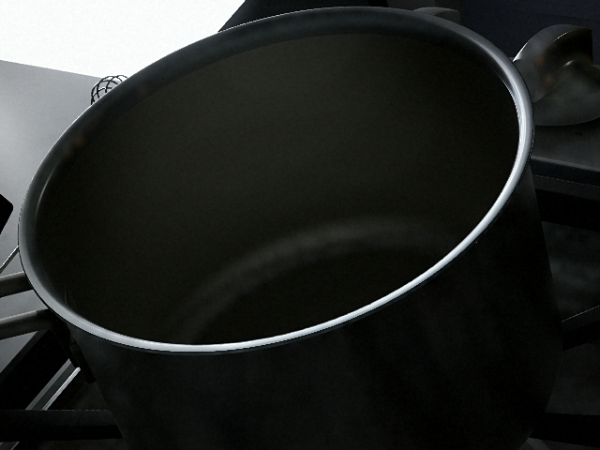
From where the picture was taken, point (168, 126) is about 58.8 cm away.
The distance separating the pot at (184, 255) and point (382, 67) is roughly 10.6 cm.
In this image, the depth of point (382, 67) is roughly 57.9 cm.
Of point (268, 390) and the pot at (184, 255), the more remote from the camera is the pot at (184, 255).
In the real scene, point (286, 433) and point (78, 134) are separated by 14.1 cm, point to point.
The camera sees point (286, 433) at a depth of 48.4 cm.
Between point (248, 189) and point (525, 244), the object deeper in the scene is point (248, 189).
